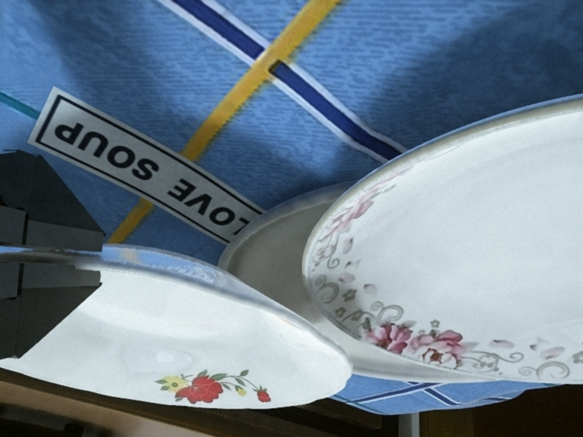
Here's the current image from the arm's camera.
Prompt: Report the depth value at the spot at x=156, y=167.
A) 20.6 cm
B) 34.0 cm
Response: A

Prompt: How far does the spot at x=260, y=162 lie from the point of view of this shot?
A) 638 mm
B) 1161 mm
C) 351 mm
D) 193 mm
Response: D

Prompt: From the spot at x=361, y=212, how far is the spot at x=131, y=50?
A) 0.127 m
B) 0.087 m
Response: B

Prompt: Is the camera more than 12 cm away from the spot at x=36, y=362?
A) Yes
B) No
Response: A

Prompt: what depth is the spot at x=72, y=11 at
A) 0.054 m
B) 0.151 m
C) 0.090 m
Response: B

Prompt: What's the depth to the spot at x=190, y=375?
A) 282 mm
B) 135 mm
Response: A

